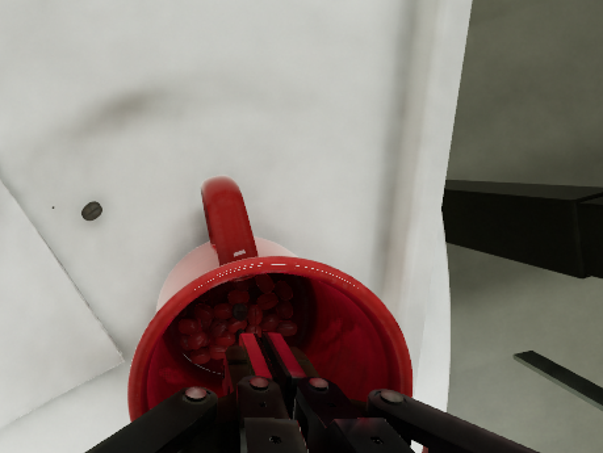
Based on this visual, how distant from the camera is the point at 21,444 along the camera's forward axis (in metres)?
0.179

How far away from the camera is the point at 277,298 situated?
209 mm

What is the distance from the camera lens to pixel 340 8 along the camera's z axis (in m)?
0.201

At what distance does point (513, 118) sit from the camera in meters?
1.091

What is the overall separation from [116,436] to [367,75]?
18.2cm

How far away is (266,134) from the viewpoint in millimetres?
198

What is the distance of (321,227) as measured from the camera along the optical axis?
0.212m

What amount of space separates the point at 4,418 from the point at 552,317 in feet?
4.105

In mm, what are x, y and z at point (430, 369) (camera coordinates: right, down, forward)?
(59, 79, 248)

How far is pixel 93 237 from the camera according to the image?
0.585ft

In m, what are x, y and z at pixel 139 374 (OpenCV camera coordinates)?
(-0.052, 0.046, 0.116)

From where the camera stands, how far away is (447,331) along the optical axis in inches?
9.75

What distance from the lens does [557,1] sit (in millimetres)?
1080

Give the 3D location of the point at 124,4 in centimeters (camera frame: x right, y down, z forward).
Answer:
(-8.1, -9.6, 17.1)
